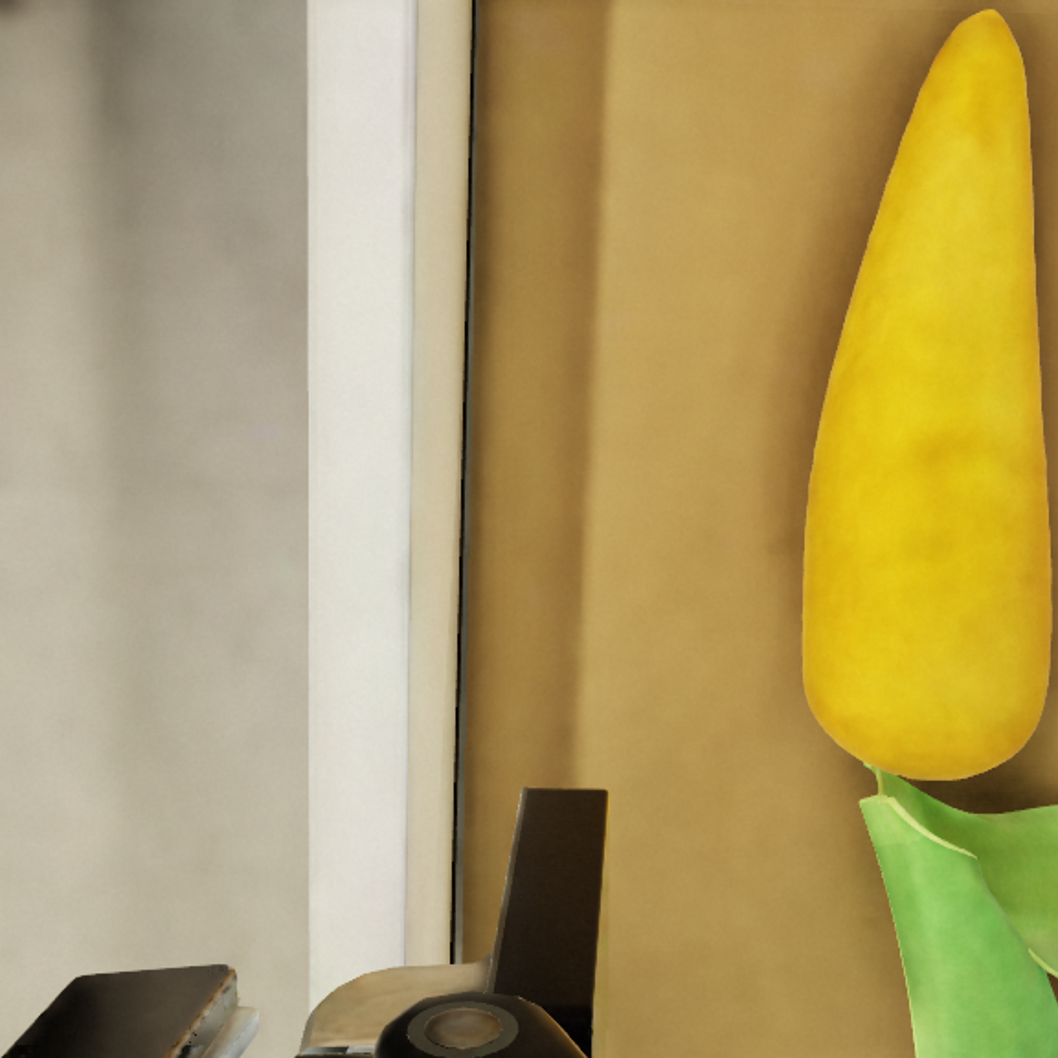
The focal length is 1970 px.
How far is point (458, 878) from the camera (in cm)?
32.6
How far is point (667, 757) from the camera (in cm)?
31.5
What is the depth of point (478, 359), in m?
0.299
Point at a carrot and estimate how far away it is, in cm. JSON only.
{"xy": [926, 643], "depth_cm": 27.0}
